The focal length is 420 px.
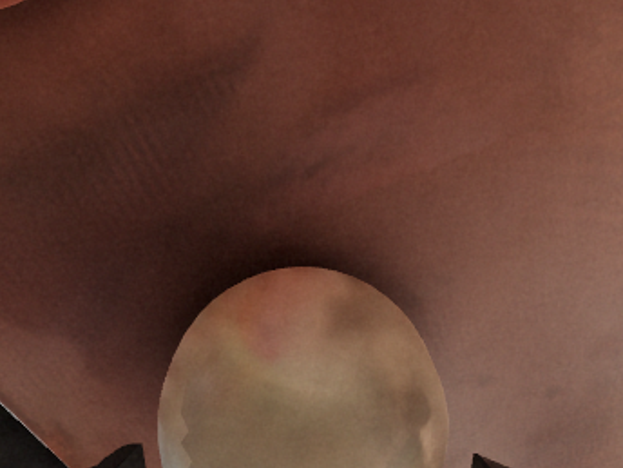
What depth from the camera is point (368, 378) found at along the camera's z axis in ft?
0.255

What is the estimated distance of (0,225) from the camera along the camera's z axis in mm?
110

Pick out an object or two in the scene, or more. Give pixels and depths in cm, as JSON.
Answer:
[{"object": "pale beige ball", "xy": [328, 436], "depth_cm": 7.1}]

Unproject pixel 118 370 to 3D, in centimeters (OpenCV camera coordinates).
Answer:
(-6.3, 4.7, 12.6)

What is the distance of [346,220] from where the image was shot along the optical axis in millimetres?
113

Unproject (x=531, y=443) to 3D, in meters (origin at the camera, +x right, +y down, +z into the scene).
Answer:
(0.081, 0.081, 0.143)

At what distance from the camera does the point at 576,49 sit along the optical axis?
104 mm

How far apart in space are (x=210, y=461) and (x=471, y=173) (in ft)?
0.296

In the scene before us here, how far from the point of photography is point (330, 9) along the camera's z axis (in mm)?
99

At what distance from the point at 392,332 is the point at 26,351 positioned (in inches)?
4.47

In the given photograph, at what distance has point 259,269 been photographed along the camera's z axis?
0.117 m

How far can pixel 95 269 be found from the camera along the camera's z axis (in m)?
0.115

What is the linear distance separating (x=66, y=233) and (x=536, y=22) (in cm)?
11.9

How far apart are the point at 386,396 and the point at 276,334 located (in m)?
0.025

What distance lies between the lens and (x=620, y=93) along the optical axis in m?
0.107

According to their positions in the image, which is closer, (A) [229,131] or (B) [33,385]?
(A) [229,131]
